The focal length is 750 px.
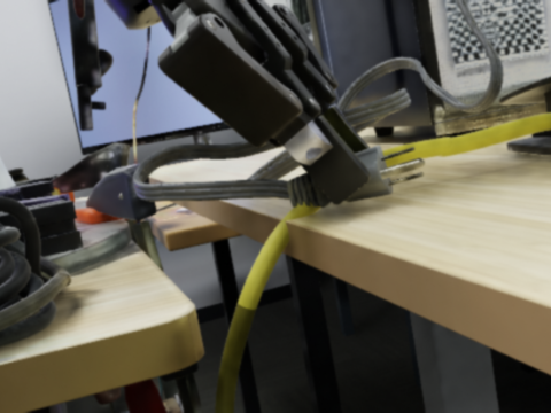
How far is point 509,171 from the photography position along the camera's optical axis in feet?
1.299

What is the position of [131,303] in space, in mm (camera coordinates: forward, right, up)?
(293, -56, -38)

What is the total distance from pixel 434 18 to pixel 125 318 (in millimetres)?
392

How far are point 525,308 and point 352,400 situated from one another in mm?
2144

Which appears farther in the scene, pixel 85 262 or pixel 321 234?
pixel 85 262

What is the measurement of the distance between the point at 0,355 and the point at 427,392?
81.4cm

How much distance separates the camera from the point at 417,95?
598 millimetres

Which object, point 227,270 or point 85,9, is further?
point 227,270

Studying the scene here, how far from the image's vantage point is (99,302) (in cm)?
30.6

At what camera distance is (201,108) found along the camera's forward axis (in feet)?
5.320

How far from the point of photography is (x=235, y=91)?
0.309 metres

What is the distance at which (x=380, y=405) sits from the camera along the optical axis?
2179 millimetres

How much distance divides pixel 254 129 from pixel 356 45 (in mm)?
412

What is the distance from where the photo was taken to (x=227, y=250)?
1.922 meters

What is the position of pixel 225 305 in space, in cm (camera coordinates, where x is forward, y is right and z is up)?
(193.3, -12.9, -25.7)

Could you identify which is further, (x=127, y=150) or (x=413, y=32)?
(x=127, y=150)

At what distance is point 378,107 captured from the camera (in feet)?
1.340
